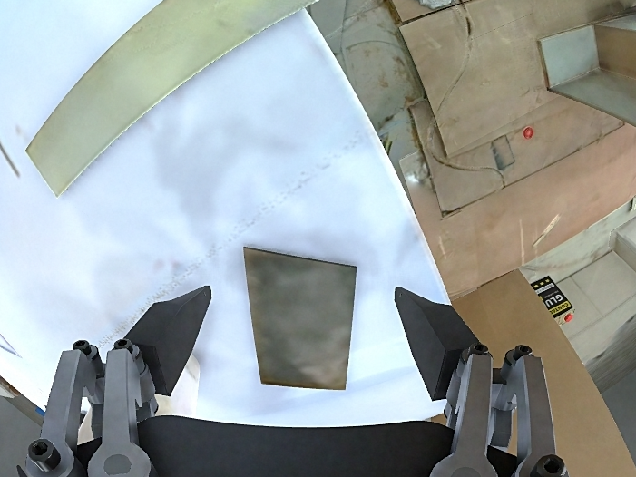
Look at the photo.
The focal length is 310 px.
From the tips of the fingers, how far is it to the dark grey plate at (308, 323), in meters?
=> 0.028 meters
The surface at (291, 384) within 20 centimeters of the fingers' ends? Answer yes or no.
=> yes
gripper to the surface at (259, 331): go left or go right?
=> left
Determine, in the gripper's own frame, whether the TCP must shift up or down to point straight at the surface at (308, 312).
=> down
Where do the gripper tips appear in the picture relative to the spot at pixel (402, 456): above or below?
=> above
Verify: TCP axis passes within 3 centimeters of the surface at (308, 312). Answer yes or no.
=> yes
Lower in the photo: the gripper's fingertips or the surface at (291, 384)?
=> the surface at (291, 384)
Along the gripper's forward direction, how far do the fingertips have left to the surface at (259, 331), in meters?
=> 0.015 meters
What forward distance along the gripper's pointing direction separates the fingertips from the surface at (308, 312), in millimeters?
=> 10 millimeters
